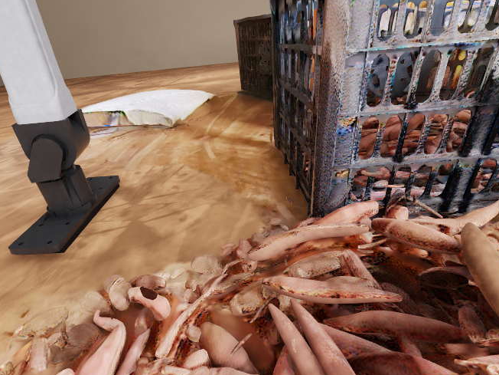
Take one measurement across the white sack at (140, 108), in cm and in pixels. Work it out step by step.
True size ~ 47.9 cm
Endpoints: (84, 108), (217, 108)
Size in pixels = 217 - 84 = 133 px
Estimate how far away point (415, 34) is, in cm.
50.6
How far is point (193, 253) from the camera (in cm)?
33.3
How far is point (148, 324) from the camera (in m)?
0.240
